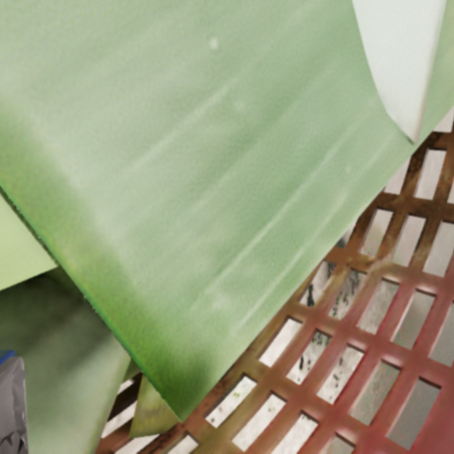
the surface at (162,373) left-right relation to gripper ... left
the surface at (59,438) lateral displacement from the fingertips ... 5.4 cm left
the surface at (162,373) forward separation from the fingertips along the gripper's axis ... 1.7 cm
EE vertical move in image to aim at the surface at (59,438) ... down
